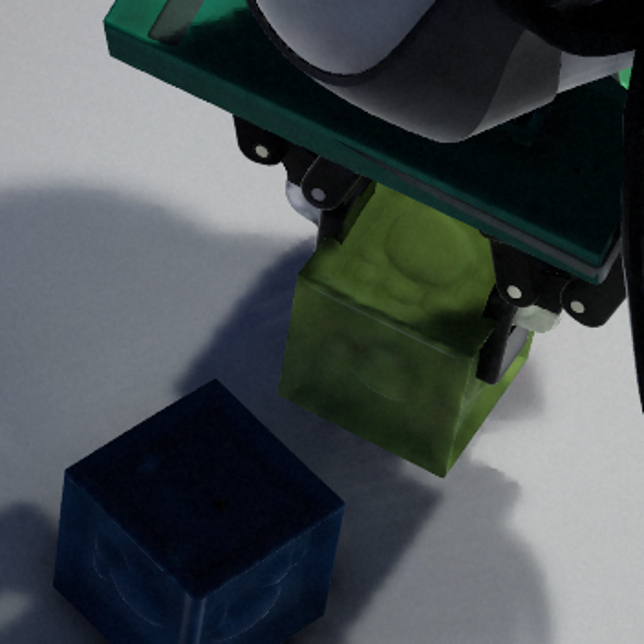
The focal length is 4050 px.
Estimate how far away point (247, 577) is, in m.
1.091
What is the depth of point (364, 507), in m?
1.163
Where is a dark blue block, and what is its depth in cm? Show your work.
Position in the image: (158, 515)
Opposite edges: (102, 634), (288, 448)
Size in the image = sqrt((288 - 102)^2 + (634 - 448)^2) = 263 px
True size ≈ 7.5 cm
Depth = focal length * true size / size in the image = 4050 * 7.5 / 263 = 115.5 cm
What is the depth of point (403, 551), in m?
1.155
